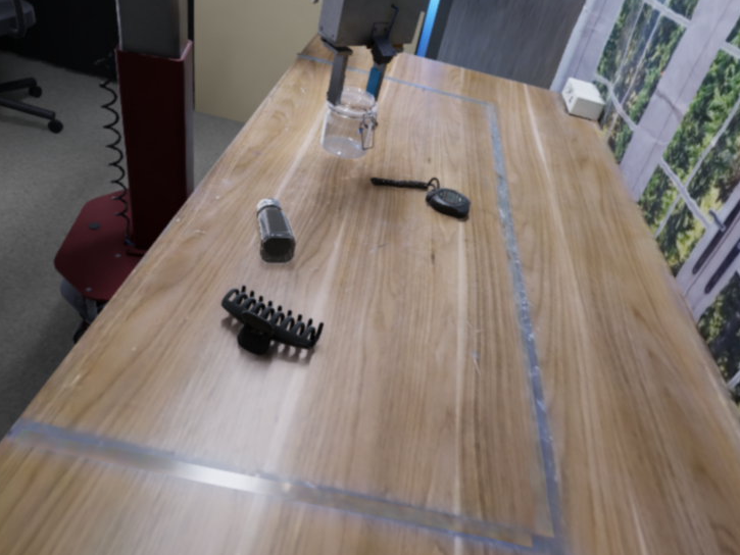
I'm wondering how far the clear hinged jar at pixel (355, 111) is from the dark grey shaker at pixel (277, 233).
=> 26.1 centimeters
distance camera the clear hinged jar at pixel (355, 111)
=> 81.2 centimeters
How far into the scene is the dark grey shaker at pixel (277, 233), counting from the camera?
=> 66.3 centimeters
